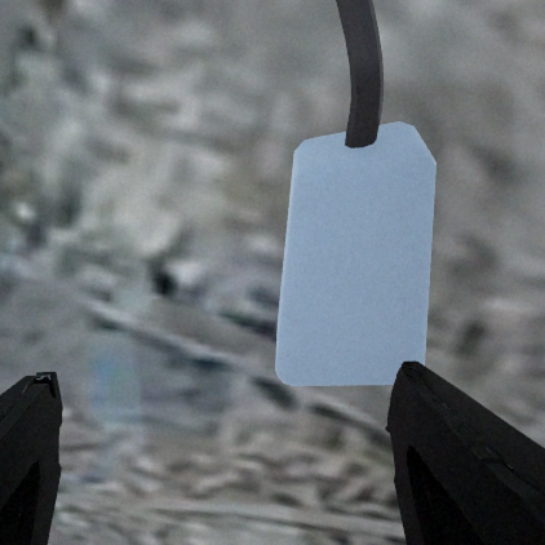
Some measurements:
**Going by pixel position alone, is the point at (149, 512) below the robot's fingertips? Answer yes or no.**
Yes.

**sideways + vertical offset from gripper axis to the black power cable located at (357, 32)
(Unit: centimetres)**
It's 2.7 cm right and 5.4 cm up in the gripper's frame.

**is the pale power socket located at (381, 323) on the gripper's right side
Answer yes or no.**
Yes.

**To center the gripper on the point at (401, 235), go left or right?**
Right for the point at (401, 235).

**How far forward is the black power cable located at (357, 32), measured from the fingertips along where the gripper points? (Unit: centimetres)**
The black power cable located at (357, 32): 4.1 cm.

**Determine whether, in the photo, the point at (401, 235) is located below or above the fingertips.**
The point at (401, 235) appears above the fingertips in the photo.

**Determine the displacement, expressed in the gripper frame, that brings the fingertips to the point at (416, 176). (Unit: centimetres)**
Measured from the fingertips in the tool frame, the point at (416, 176) lies 3.8 cm right, 2.9 cm up and 2.8 cm forward.

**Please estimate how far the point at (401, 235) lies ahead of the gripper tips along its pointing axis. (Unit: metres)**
It's 0.028 m.

